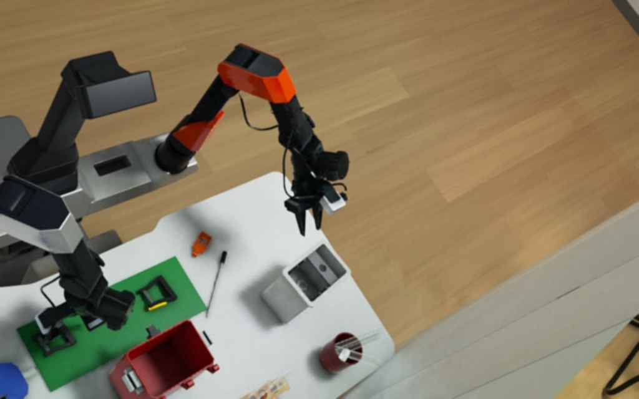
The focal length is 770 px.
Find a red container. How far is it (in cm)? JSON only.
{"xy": [150, 365], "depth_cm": 167.5}
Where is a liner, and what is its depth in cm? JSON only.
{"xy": [281, 295], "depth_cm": 183.7}
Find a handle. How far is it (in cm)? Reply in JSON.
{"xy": [166, 286], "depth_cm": 176.4}
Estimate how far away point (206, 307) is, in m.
1.81
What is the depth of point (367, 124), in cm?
346.5
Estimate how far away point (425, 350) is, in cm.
163.4
